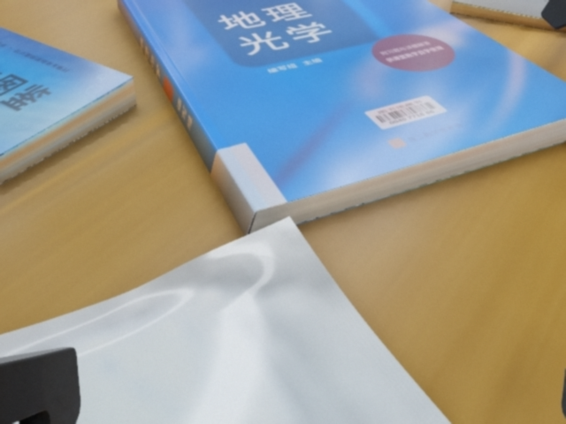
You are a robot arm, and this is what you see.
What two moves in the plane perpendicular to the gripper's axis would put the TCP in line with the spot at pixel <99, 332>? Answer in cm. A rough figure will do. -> left: 8, down: 3
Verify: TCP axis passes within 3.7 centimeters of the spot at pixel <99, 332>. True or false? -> false
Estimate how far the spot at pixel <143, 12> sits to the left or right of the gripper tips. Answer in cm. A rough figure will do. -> left: 11
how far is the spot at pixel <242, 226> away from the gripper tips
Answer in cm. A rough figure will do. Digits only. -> 14
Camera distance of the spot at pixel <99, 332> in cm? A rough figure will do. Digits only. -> 21
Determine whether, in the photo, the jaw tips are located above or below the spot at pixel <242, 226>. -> below
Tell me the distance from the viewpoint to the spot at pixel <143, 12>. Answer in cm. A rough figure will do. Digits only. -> 40
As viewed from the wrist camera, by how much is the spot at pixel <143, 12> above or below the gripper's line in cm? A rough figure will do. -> up: 11
